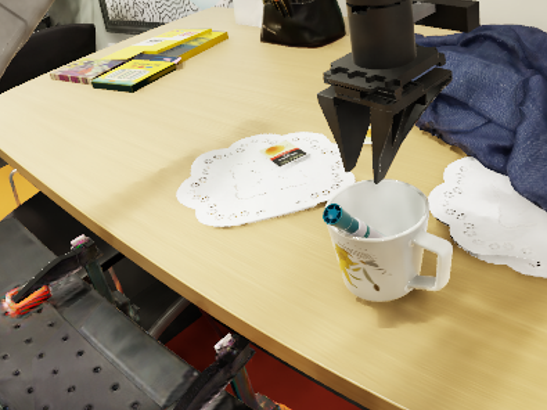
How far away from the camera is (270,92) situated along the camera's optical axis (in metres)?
0.986

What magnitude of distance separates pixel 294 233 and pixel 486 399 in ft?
0.979

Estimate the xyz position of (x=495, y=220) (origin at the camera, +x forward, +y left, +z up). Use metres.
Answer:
(0.560, -0.245, -0.022)

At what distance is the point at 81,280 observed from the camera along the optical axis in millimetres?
495

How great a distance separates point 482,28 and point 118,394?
0.782 meters

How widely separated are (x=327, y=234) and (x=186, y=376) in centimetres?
27.0

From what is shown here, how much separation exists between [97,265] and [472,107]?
20.80 inches

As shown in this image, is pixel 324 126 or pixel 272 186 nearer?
pixel 272 186

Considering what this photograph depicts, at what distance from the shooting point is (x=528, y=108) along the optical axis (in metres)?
0.609

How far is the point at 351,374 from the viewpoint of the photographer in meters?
0.437

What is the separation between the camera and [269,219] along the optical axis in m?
0.647

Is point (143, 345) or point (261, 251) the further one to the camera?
point (261, 251)

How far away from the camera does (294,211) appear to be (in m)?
0.646

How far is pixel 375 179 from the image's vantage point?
471 mm

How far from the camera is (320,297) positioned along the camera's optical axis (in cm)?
52.3

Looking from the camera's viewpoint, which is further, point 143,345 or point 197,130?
point 197,130

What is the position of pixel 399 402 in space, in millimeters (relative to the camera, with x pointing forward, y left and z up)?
(404, -97, -161)
